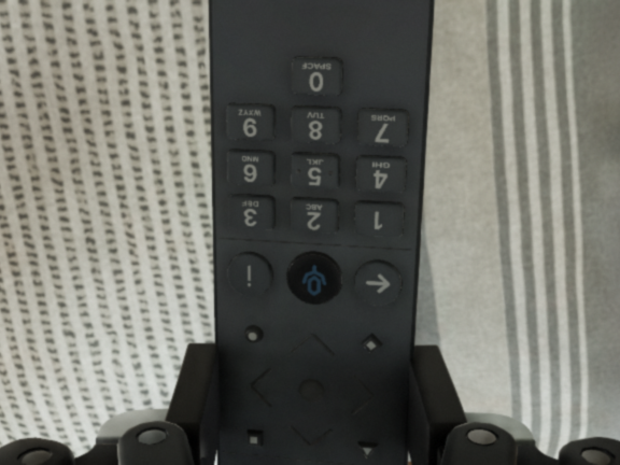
Which one is more in the foreground, the point at 323,111 or the point at 559,239?
Answer: point at 323,111
Give me the range from the camera to the point at 360,156. [inches] No need to be exact.
Answer: 7
In terms of depth, which comes first from the camera: the point at 242,357 or the point at 527,437?
Answer: point at 527,437
Along the viewing direction, how far away is the point at 348,14? [inches] No need to be exact.
Answer: 6
the depth at the point at 393,189? [inches] No need to be exact.
Answer: 7
